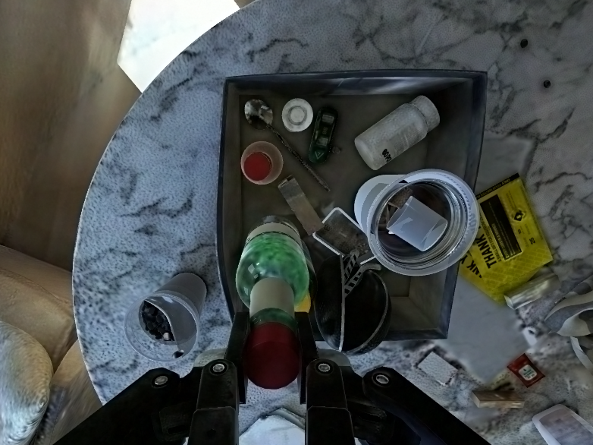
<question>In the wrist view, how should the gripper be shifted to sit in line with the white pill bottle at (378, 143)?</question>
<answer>The move is 133 millimetres to the right and 83 millimetres up.</answer>
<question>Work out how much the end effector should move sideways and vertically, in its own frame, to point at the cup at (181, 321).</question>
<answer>The sideways and vertical offset from the gripper's axis to the cup at (181, 321) is 113 millimetres to the left and 128 millimetres down.</answer>
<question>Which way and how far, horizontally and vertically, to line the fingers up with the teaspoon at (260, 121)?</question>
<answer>Shift it 16 millimetres to the left and 112 millimetres up.</answer>
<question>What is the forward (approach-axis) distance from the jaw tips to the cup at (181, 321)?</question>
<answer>The cup at (181, 321): 214 millimetres.</answer>
